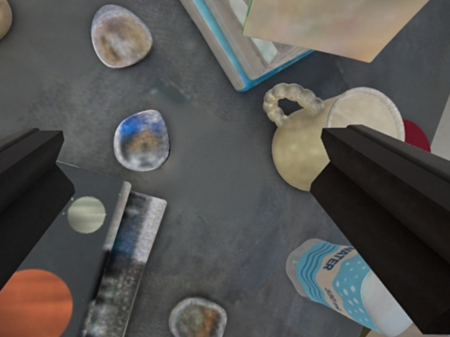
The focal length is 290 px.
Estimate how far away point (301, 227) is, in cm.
32.4
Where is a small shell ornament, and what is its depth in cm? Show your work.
Location: (123, 49)
Opposite edges: (104, 5), (134, 65)
Apparent size = √((134 - 104)² + (65 - 5)²) = 67 px
Actual size ≈ 6.2 cm
Depth = focal length · actual size / apparent size = 290 · 6.2 / 67 = 26.8 cm
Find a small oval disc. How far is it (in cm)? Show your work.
Location: (193, 324)
Opposite edges: (168, 319), (226, 319)
Apparent size = 226 - 168 = 58 px
Actual size ≈ 6.0 cm
Depth = focal length · actual size / apparent size = 290 · 6.0 / 58 = 30.0 cm
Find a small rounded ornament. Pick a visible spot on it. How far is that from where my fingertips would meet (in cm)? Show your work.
Where the fingertips would meet: pixel (191, 146), depth ≈ 10.7 cm
Small rounded ornament: pixel (140, 146), depth ≈ 28.5 cm
Ahead = object depth - fingertip depth = 28.5 - 10.7 = 17.8 cm
Right of the fingertips ≈ -4.5 cm
Down from the fingertips ≈ -2.7 cm
Straight-line distance = √(ahead² + right² + down²) = √(17.8² + (-4.5)² + (-2.7)²) = 18.6 cm
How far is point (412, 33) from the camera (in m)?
0.375
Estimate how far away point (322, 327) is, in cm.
32.4
